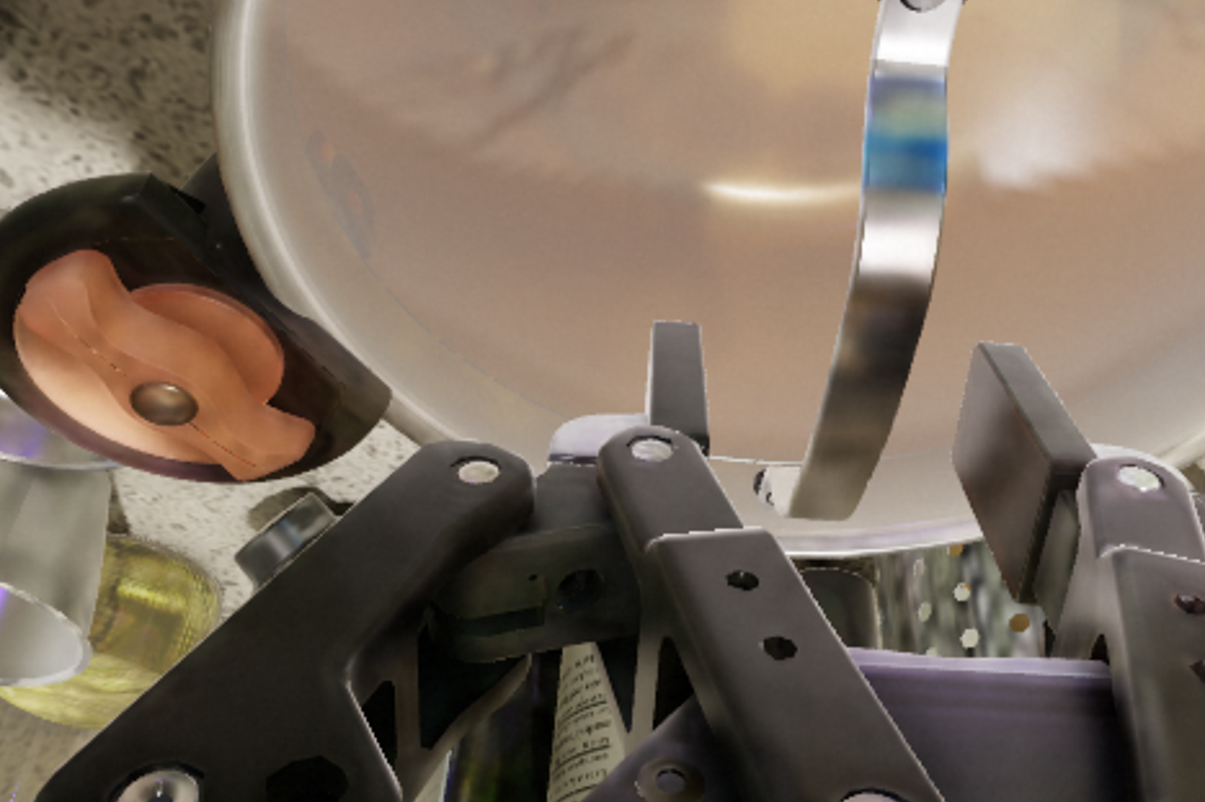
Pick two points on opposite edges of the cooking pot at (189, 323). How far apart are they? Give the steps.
Actual span ≈ 7.3 cm
Edges: (49, 190), (262, 481)
Apparent span = √((262 − 49)² + (481 − 190)²) = 361 px
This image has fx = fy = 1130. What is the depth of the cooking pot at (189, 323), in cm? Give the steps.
Distance from the camera = focal length × actual span / apparent span = 1130 × 7.3 / 361 = 22.9 cm
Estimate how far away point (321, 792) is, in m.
0.08
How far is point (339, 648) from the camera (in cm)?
9.1
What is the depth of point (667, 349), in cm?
15.5
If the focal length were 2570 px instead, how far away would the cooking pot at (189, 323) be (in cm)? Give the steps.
Distance from the camera = focal length × actual span / apparent span = 2570 × 7.3 / 361 = 52.0 cm
